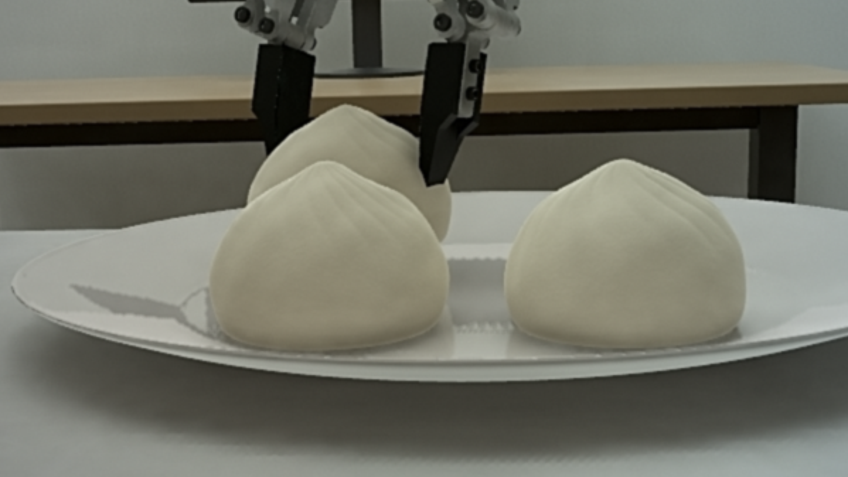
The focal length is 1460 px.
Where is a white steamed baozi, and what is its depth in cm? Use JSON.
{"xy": [632, 262], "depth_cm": 41.3}
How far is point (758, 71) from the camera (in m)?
2.312
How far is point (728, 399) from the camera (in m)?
0.391
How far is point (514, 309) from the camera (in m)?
0.444
